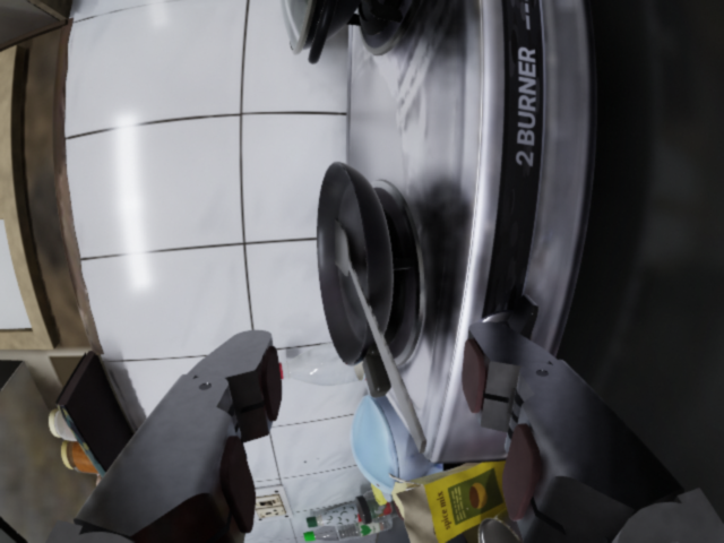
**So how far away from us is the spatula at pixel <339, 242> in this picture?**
About 373 mm.

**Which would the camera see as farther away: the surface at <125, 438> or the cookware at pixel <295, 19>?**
The surface at <125, 438> is deeper.

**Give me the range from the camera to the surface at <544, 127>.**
The depth is 179 mm.

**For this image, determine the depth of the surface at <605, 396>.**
Its depth is about 232 mm.

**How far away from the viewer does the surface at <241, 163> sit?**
It's 453 mm away.

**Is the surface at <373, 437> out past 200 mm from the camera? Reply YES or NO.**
YES

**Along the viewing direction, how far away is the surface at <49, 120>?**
318 mm from the camera.

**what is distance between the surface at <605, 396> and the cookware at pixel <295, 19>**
Straight line: 461 mm.

